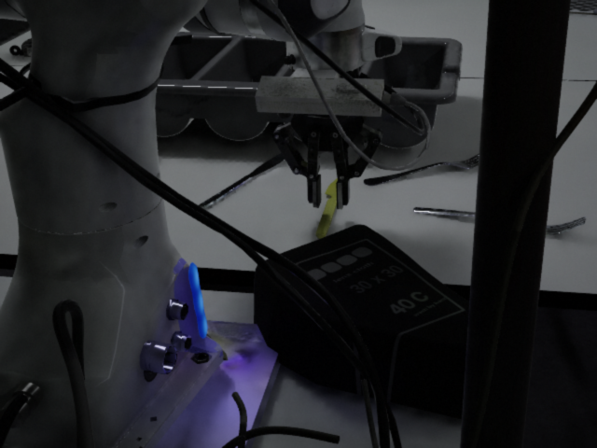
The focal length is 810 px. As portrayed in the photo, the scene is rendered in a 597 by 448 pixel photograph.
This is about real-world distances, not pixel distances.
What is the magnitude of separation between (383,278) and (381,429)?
0.18 m

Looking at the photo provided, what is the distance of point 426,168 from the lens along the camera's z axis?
3.704ft

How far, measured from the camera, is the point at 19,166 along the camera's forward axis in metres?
0.57

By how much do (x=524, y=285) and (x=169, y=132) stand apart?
938mm

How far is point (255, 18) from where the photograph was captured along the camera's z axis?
30.84 inches

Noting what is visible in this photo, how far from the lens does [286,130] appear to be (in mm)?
964

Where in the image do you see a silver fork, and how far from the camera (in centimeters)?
[463,164], 115.2 centimeters

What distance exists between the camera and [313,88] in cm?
84.7

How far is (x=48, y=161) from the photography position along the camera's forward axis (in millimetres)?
553

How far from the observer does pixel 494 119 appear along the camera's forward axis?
36.7cm

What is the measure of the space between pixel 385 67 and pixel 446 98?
1.004 feet

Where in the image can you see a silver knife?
(212, 201)

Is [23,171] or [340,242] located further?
[340,242]

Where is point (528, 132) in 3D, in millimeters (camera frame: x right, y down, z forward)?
(102, -41, 363)

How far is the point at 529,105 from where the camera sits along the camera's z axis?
357 millimetres

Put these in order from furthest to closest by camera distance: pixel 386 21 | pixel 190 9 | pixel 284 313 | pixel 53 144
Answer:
pixel 386 21, pixel 284 313, pixel 53 144, pixel 190 9

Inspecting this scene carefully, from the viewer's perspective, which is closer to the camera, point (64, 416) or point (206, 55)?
point (64, 416)

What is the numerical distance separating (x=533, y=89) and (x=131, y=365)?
0.36 metres

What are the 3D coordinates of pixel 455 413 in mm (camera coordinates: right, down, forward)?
(123, 148, 636)
